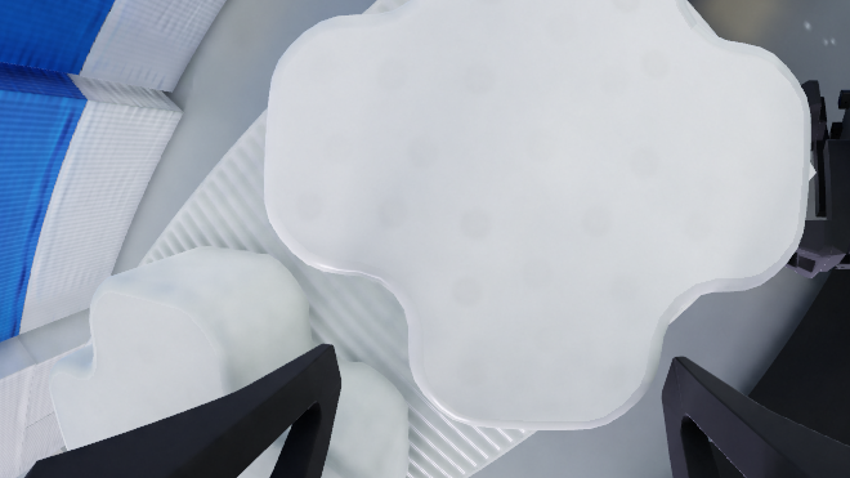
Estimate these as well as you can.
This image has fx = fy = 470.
### Which way is pixel (532, 130) from the fingertips, left or right, and how far?
0.6 cm to the right.

### Please find the distance between pixel (614, 41) and the gripper's fingertips.
8.0 cm.

### What vertical offset, in the gripper frame, lies between pixel (532, 130) and the gripper's approach axis?
5.6 cm up.

